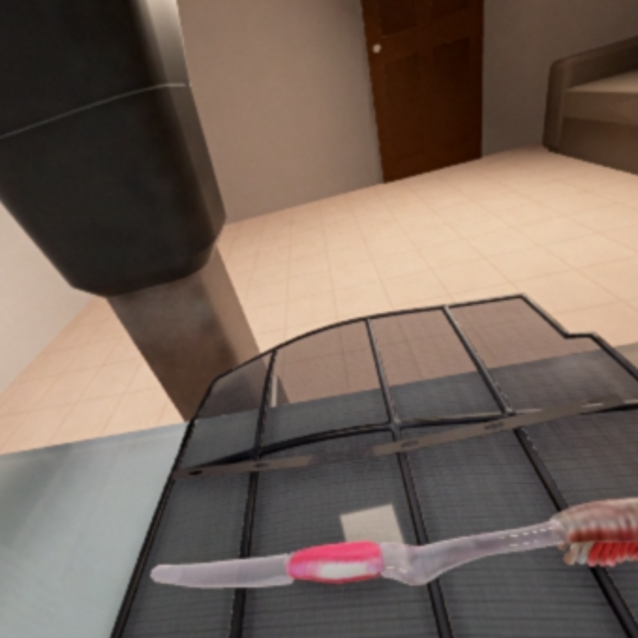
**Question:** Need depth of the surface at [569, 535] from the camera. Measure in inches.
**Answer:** 5.1

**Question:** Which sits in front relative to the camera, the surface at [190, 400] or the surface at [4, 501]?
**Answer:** surface at [4, 501]

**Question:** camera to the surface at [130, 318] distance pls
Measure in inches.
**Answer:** 12.6

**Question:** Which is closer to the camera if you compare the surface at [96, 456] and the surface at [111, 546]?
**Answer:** surface at [111, 546]

